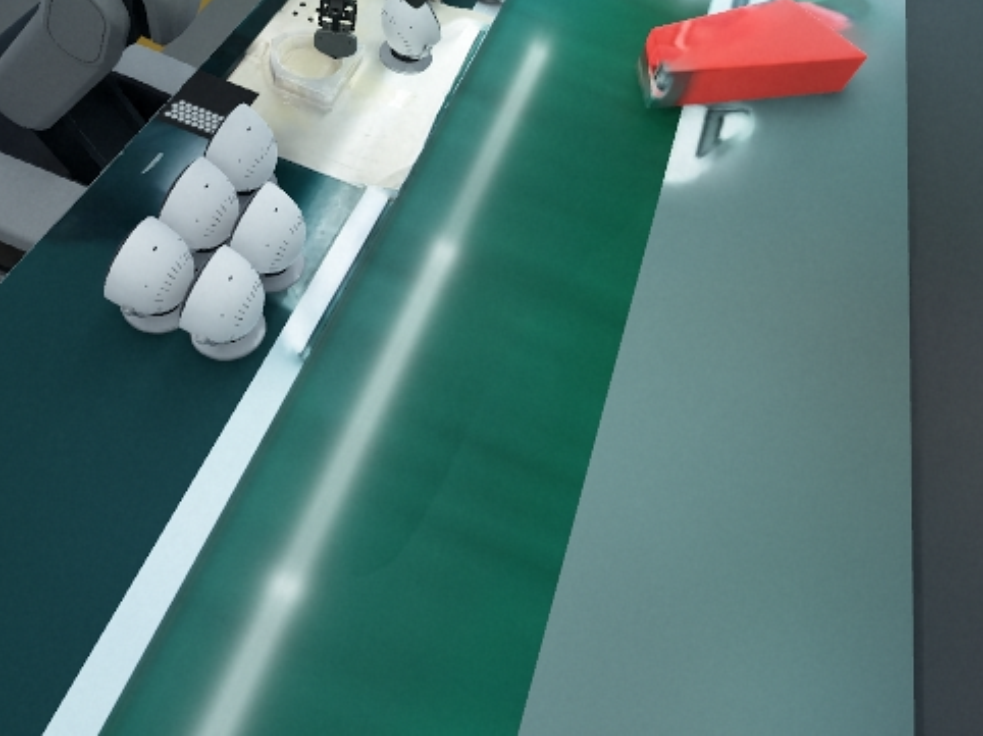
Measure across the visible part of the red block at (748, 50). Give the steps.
Actual size: about 19.1 cm
Edge pixels: (745, 6), (753, 99)
Size in the image = sqrt((753 - 745)^2 + (99 - 6)^2) = 93 px
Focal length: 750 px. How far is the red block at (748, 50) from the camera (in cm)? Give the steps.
Distance = focal length * actual size / size in the image = 750 * 19.1 / 93 = 154.0 cm
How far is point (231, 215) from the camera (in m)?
1.003
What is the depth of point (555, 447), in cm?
101.3
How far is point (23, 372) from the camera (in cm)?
92.3
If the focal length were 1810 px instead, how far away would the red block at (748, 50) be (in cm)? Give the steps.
Distance = focal length * actual size / size in the image = 1810 * 19.1 / 93 = 371.7 cm
